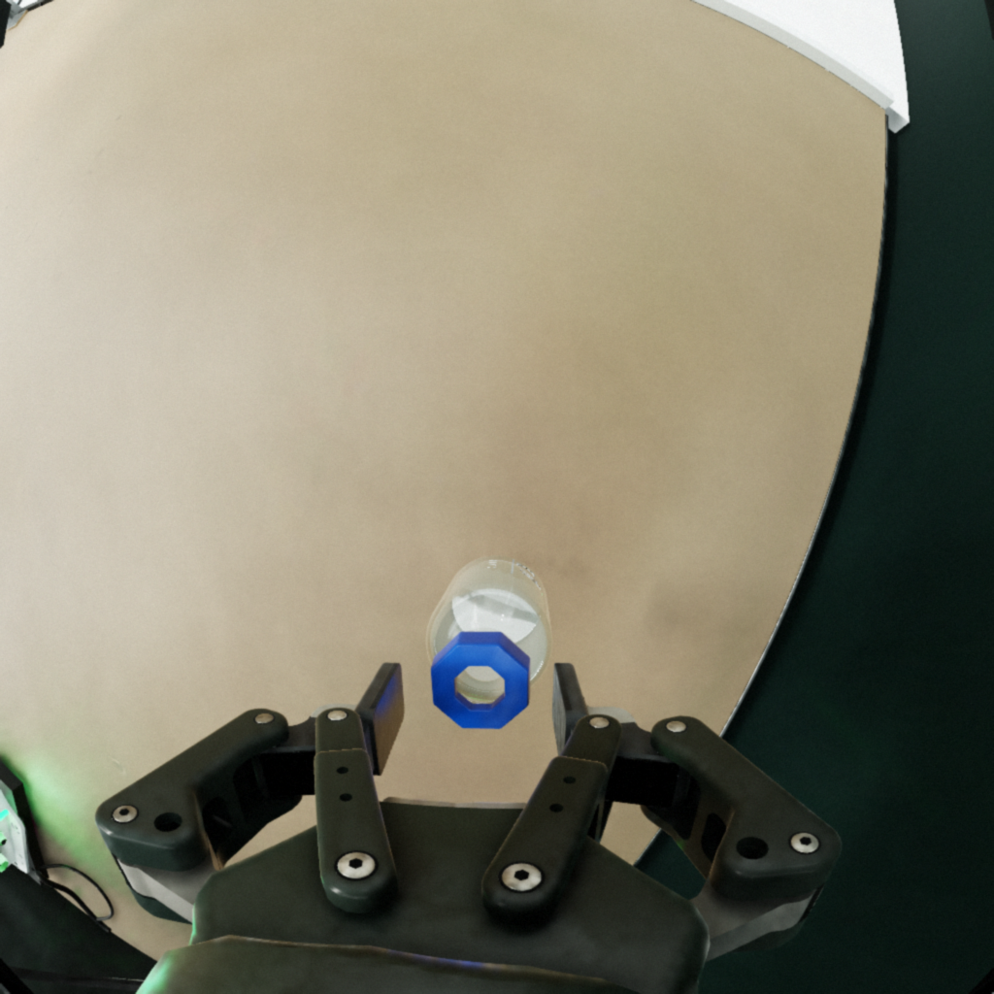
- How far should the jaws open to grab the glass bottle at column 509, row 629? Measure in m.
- That'd be about 0.05m.
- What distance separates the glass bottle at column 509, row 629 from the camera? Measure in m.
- Depth: 0.19m.
